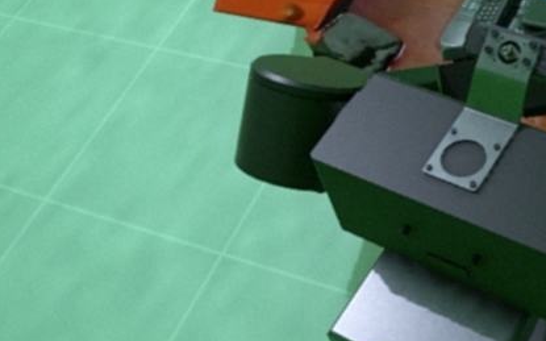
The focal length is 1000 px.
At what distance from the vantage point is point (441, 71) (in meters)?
1.224

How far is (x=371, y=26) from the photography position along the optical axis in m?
1.685

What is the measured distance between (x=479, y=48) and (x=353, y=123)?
0.132 meters

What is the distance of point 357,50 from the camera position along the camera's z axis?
164.1 cm

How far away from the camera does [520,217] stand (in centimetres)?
78.8

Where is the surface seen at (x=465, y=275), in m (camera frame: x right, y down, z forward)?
(0.169, 0.093, 0.877)

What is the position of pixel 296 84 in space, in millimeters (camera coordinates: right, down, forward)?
(22, -79, 921)

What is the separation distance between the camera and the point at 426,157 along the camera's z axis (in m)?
0.850

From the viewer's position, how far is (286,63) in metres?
0.980

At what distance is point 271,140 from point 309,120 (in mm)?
42

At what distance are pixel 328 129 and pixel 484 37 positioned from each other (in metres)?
0.173

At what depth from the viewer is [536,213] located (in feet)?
2.577

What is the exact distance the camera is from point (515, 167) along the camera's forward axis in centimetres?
81.7

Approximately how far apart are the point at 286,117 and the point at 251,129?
1.68 inches

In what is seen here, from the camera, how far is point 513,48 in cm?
83.9

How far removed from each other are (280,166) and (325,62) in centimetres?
13.4

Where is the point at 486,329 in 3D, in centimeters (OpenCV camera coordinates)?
(18.5, 13.9, 86.7)
